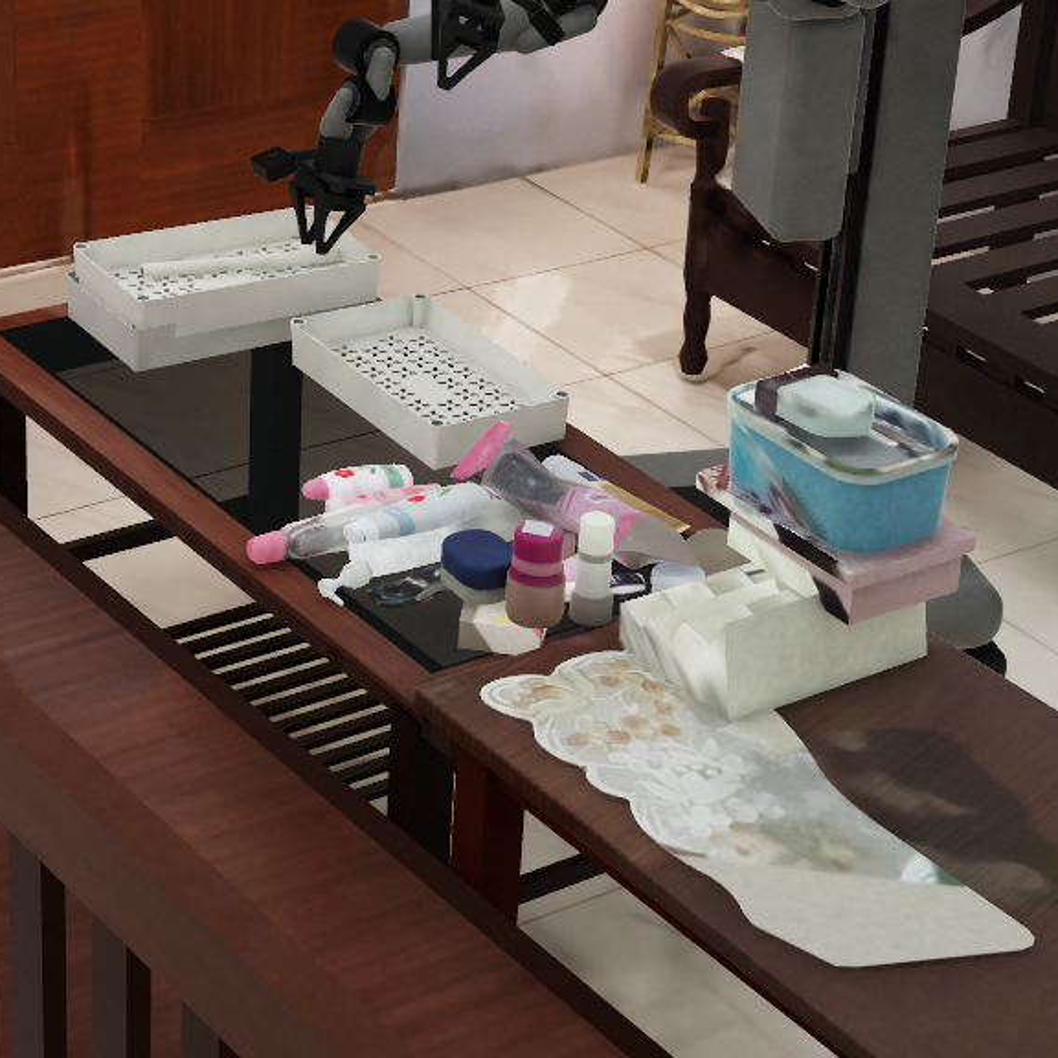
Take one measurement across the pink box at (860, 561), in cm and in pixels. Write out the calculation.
Physical span: about 23.7 cm
Edges: (729, 530), (958, 585)
Span in pixels = sqrt((958 - 729)^2 + (585 - 530)^2) = 236 px
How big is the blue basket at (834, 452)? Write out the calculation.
Physical span: about 24.2 cm
Edges: (727, 395), (940, 516)
Span in pixels = sqrt((940 - 727)^2 + (516 - 395)^2) = 245 px
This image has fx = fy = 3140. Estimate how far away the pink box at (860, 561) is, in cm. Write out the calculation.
Distance = focal length * physical span / span in pixels = 3140 * 23.7 / 236 = 315.3 cm
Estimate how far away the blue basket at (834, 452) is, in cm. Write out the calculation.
Distance = focal length * physical span / span in pixels = 3140 * 24.2 / 245 = 310.2 cm
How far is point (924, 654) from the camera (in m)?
3.180
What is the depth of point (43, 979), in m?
2.358
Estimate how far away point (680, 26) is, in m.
5.393
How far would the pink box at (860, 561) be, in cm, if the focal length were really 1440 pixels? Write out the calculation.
Distance = focal length * physical span / span in pixels = 1440 * 23.7 / 236 = 144.6 cm
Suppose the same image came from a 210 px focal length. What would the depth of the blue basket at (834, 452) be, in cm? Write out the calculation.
Distance = focal length * physical span / span in pixels = 210 * 24.2 / 245 = 20.7 cm
